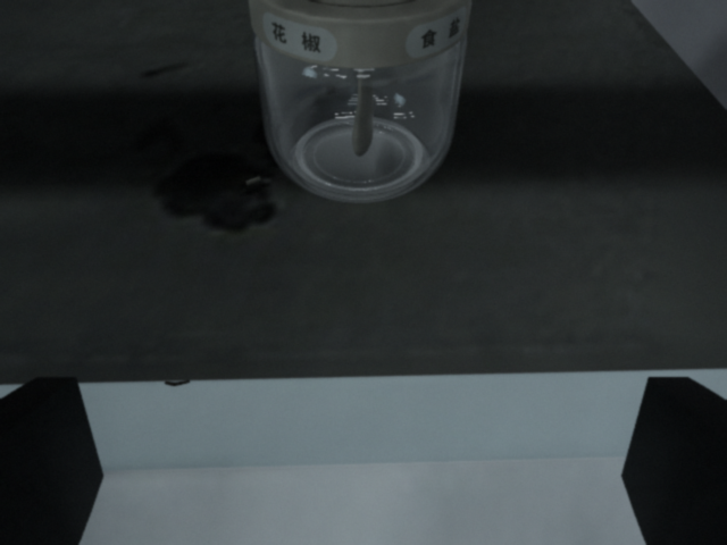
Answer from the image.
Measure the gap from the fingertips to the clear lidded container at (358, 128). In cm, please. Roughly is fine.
About 13 cm.
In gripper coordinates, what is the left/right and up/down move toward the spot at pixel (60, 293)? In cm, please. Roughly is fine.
Left 11 cm and down 4 cm.
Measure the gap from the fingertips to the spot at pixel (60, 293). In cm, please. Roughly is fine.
About 16 cm.
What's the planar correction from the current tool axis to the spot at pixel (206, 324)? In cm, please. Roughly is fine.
Left 5 cm and down 4 cm.
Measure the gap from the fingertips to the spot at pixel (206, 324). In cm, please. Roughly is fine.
About 12 cm.
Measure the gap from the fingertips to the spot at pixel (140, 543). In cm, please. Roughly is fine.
About 9 cm.
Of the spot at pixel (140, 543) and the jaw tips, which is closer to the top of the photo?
The jaw tips.
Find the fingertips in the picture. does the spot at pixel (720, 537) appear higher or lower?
Lower.
